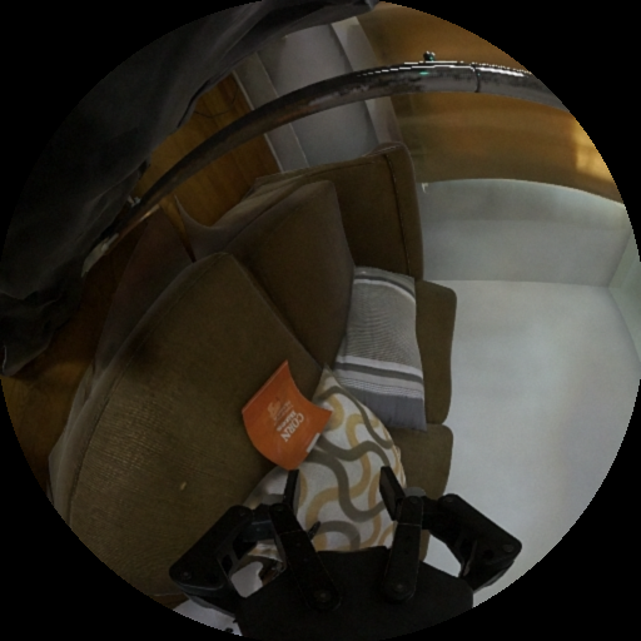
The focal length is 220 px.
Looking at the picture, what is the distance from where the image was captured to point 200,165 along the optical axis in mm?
153

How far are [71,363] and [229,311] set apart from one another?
0.515 metres

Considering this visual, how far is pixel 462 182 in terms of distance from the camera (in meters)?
0.856

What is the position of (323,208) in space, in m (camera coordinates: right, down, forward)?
(0.009, -0.319, 0.584)

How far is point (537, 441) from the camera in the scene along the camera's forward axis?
588 mm

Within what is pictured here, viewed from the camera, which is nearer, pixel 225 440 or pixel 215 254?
pixel 225 440

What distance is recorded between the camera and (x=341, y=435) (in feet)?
1.156

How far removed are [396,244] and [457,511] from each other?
917 millimetres

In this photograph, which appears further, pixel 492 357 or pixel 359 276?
pixel 492 357

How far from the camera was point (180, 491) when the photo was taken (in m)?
0.166

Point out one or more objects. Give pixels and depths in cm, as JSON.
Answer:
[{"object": "metal clothes rack", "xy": [247, 125], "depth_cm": 11.7}, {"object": "grey striped pillow", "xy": [371, 369], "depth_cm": 60.8}, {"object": "orange packet", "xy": [293, 431], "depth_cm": 32.1}]

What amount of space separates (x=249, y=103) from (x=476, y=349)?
183.4cm

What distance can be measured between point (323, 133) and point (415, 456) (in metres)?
1.450

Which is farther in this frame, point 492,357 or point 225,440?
point 492,357

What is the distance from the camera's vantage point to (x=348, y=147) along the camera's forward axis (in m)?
0.914

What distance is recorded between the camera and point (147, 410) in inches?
6.52

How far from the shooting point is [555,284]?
38.94 inches

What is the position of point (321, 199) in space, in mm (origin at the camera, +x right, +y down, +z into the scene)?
(2, -344, 576)
